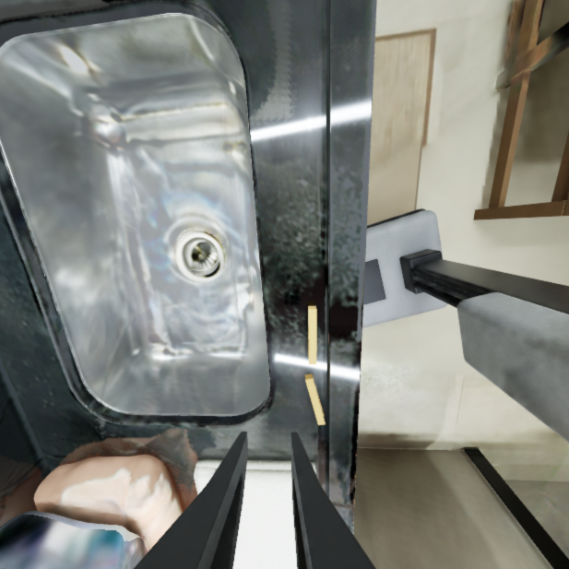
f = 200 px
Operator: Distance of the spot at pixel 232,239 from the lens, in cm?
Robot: ~41.2 centimetres
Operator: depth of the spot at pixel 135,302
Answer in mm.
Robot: ~440 millimetres
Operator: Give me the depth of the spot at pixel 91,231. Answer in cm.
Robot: ~36.2 centimetres
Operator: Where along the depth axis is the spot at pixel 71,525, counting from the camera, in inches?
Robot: ~11.6 inches
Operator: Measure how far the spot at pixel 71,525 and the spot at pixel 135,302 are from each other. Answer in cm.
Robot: ~34.3 centimetres
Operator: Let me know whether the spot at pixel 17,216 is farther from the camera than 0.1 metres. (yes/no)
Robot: yes
